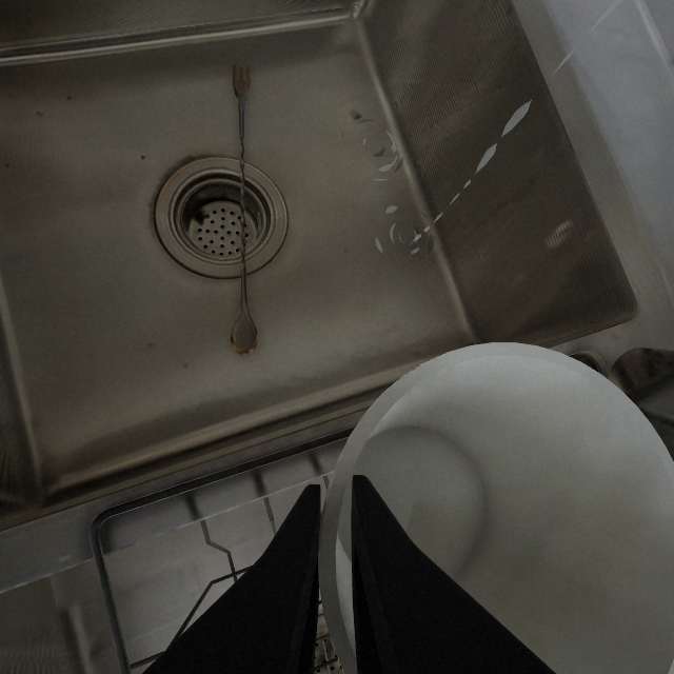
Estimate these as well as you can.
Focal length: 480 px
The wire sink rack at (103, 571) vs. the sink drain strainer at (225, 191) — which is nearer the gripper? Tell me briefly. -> The wire sink rack — that one's closer.
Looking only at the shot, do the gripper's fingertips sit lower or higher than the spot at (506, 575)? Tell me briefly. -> The gripper's fingertips are higher in the shot.
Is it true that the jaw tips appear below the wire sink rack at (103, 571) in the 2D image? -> No.
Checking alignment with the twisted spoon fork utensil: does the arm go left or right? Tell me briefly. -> Should be left.
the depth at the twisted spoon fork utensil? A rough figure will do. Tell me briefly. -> 39 cm or so.
